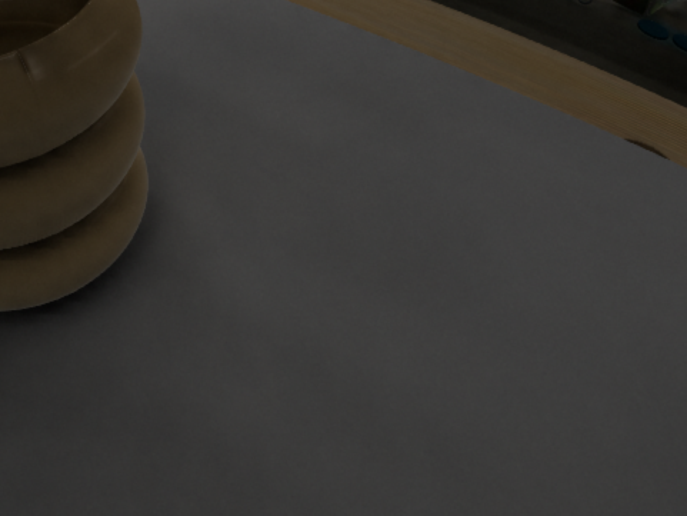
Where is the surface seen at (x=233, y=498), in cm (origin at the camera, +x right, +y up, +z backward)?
(-3.1, -7.1, -19.7)

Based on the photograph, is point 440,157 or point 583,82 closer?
point 440,157

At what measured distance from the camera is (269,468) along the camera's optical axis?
205 millimetres

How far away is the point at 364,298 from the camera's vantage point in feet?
0.829

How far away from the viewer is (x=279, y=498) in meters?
0.200

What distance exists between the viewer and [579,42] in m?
1.696

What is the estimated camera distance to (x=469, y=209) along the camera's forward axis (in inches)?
11.42

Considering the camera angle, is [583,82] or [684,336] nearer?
[684,336]

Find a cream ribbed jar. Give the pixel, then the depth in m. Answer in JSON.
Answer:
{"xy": [36, 167], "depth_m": 0.181}

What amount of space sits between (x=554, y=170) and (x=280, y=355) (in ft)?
0.529

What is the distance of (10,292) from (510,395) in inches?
6.59

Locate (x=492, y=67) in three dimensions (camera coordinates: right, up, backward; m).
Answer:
(0.091, 0.112, -0.405)

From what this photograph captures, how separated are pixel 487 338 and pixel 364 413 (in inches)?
2.19

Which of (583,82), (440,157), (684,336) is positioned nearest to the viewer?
(684,336)

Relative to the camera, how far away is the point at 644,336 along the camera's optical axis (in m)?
0.257

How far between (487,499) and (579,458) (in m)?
0.036

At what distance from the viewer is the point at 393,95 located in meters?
0.335

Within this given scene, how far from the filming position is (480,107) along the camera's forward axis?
1.110ft
